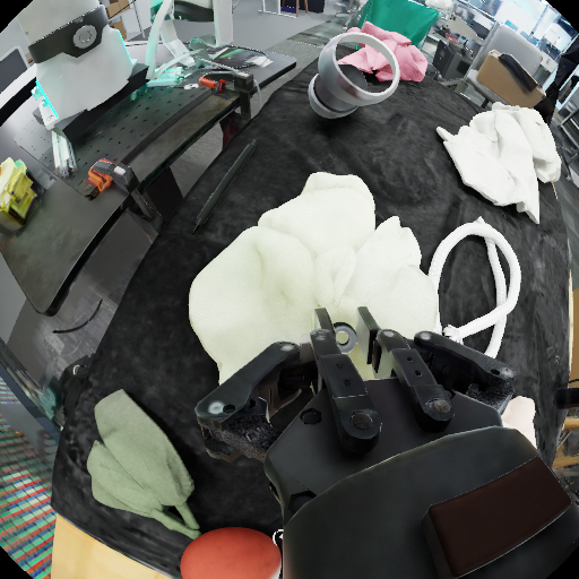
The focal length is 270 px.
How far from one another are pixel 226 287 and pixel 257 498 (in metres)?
0.185

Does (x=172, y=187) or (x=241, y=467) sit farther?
(x=172, y=187)

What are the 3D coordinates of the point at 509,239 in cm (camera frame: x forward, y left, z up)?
(28.6, -31.5, 7.2)

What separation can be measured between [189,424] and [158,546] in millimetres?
147

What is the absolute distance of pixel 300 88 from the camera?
33.8 cm

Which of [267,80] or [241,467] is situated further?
[267,80]

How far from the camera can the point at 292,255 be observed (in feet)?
0.614

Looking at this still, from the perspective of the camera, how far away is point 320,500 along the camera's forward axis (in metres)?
0.041

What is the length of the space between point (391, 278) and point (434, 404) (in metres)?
0.132

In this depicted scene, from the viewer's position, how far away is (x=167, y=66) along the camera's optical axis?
27.8cm

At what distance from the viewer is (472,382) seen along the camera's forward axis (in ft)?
0.313

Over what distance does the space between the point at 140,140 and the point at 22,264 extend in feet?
0.781

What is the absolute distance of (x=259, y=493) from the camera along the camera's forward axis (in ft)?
0.598

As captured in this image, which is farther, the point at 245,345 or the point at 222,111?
the point at 222,111

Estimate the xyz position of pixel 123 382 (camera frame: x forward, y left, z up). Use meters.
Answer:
(0.201, 0.152, -0.086)

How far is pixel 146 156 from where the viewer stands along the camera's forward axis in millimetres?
286

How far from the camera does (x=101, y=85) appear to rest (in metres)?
0.225
